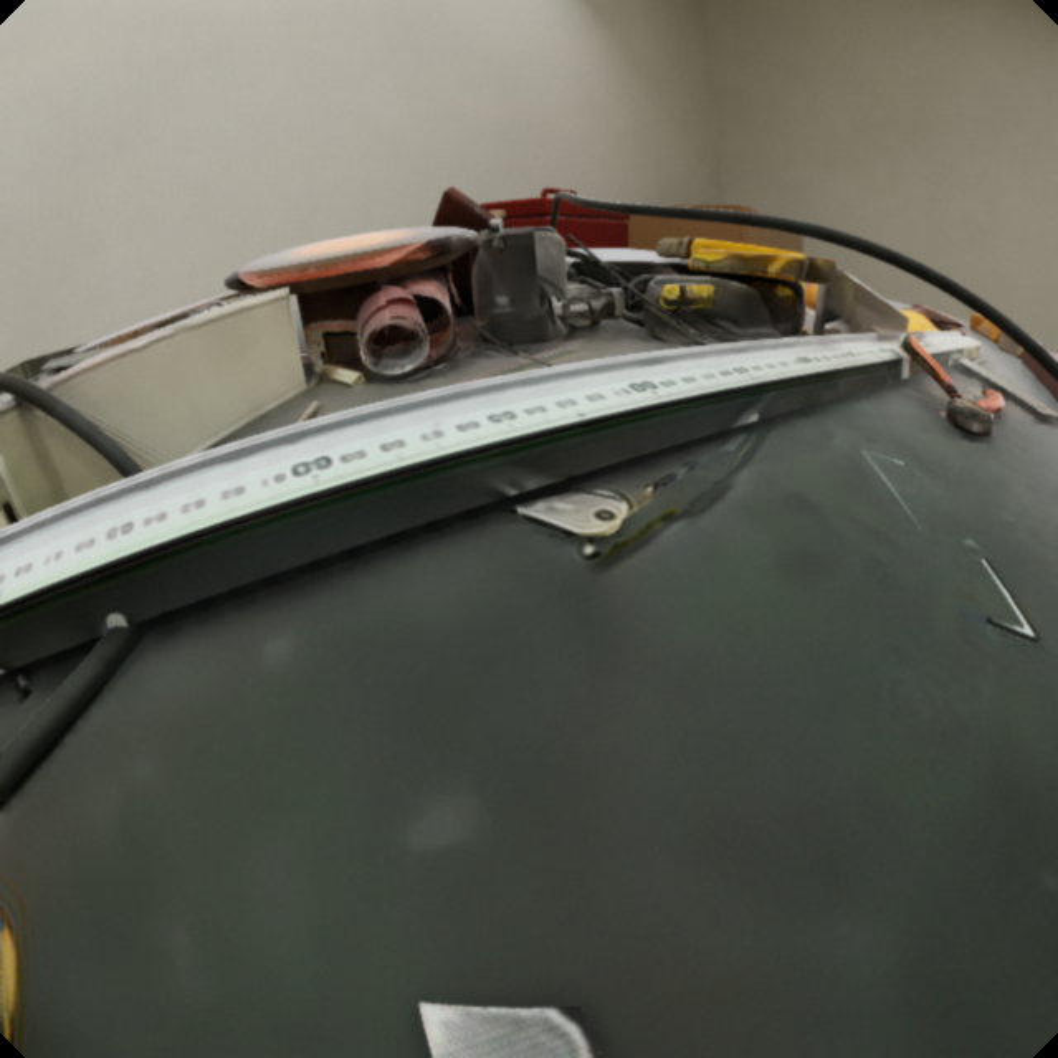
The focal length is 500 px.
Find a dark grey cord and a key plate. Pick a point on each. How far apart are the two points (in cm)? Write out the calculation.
Dark grey cord: at (58, 706), depth ≈ 6.6 cm
Key plate: at (599, 516), depth ≈ 12.1 cm
Gap across the image ≈ 11.9 cm
Depth gap = 12.1 - 6.6 = 5.5 cm
Straight-line distance = √(gap across the image² + depth gap²) = √(11.9² + 5.5²) = 13.1 cm
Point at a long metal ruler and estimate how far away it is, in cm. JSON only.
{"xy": [202, 531], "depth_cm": 9.0}
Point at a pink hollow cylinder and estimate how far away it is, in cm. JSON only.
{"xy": [394, 338], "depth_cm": 27.9}
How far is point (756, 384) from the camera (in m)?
0.16
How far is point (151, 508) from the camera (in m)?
0.09
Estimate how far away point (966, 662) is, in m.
0.07
